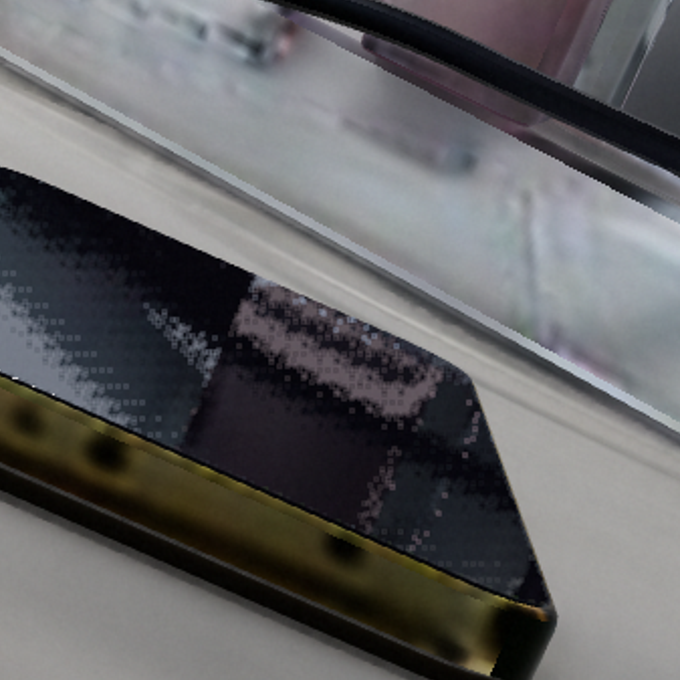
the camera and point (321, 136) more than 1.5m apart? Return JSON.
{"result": false}
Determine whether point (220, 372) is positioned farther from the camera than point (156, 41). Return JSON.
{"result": false}
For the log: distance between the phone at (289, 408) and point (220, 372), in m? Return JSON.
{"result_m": 0.010}
